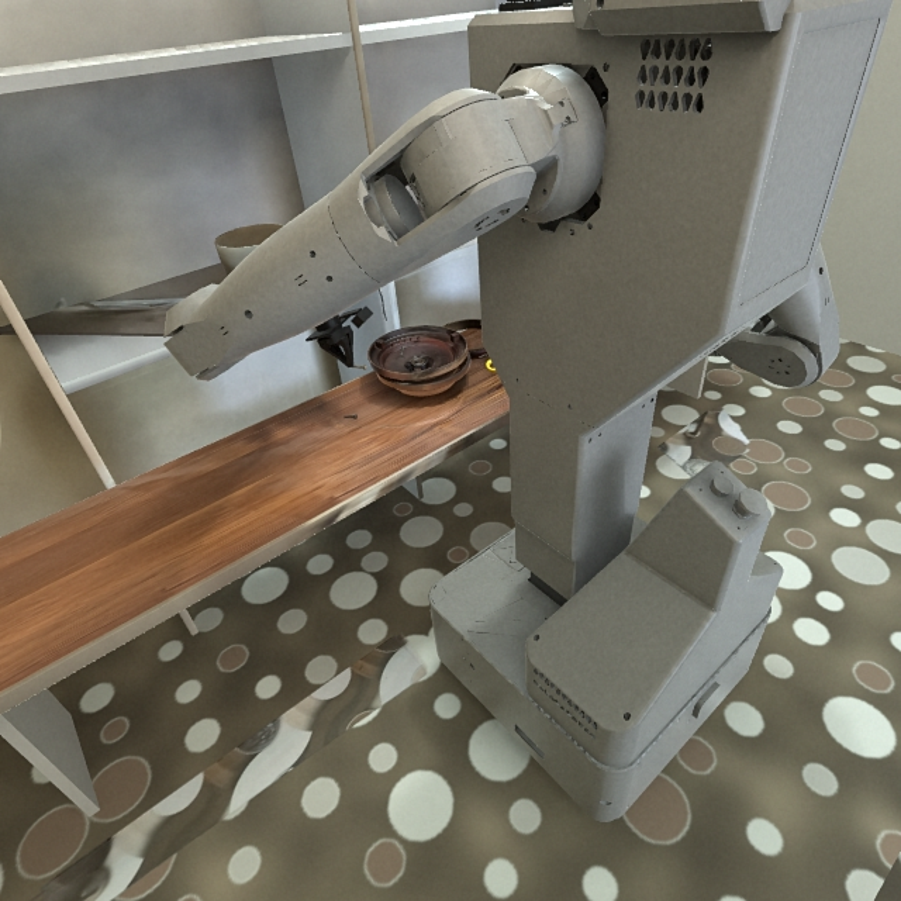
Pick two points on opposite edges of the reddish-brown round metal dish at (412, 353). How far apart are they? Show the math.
Real size: about 24.0 cm
Endpoints: (367, 353), (467, 353)
Size in pixels = 467 - 367 = 100 px
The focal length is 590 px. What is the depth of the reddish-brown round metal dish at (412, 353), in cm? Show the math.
Depth = focal length * real size / size in pixels = 590 * 24.0 / 100 = 141.6 cm
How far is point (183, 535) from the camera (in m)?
1.050
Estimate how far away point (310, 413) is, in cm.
133.6
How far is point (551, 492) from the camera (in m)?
0.968
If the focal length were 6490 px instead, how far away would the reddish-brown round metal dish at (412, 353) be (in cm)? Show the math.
Depth = focal length * real size / size in pixels = 6490 * 24.0 / 100 = 1557.6 cm
